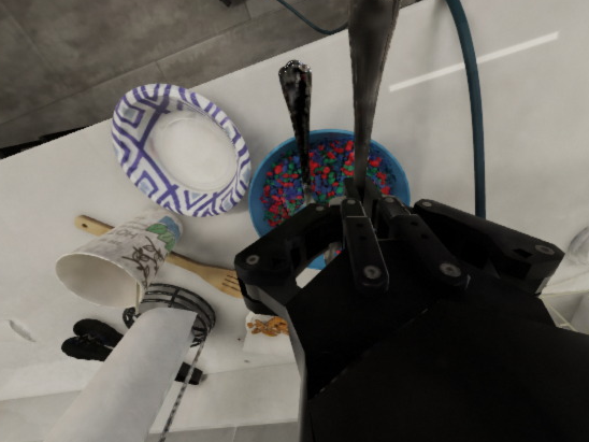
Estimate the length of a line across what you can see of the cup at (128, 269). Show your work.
Real size ~ 8.7 cm
Edge pixels: (108, 231), (143, 296)
Size in pixels = sqrt((143 - 108)**2 + (296 - 231)**2) = 74 px
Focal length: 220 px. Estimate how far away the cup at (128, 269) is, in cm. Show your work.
Depth = focal length * real size / size in pixels = 220 * 8.7 / 74 = 25.9 cm
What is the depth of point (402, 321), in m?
0.066
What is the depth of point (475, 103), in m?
0.199
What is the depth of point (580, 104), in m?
0.245
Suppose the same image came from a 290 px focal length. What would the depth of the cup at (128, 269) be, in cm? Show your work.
Depth = focal length * real size / size in pixels = 290 * 8.7 / 74 = 34.1 cm
